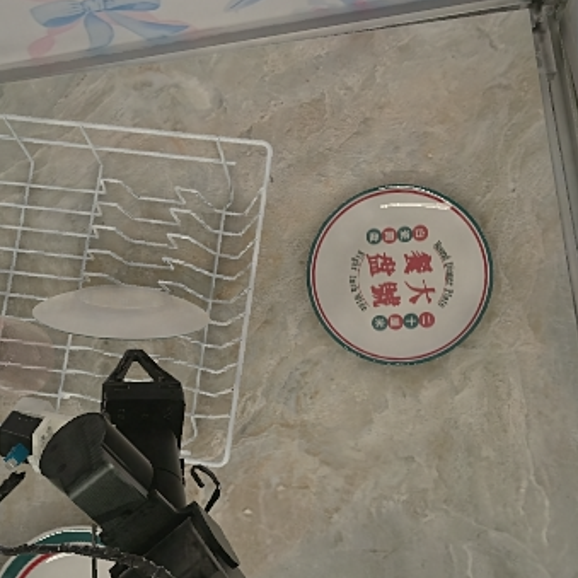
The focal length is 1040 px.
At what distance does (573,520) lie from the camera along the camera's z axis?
1067 millimetres

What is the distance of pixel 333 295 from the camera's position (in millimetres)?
1122

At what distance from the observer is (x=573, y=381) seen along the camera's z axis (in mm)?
1095

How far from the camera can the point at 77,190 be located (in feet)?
3.80

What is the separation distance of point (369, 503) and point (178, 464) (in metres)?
0.33

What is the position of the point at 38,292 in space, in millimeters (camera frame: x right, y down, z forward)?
(-282, 4, 1168)

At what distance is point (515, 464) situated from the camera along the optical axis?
3.555ft

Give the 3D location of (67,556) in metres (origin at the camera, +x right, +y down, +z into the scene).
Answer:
(-0.227, 0.275, 1.057)

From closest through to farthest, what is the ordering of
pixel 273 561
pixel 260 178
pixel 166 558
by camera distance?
pixel 166 558
pixel 273 561
pixel 260 178

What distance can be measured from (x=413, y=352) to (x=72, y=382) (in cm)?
37.5

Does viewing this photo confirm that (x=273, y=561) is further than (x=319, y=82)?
No

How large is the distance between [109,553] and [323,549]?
1.439 ft

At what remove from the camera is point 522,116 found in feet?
3.79

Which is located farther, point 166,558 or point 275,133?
point 275,133

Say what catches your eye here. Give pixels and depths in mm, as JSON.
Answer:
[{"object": "white plate", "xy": [137, 306], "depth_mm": 1040}]

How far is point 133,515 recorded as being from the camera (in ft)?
2.41

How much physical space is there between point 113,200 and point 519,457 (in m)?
0.53

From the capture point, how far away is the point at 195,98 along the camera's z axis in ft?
3.92
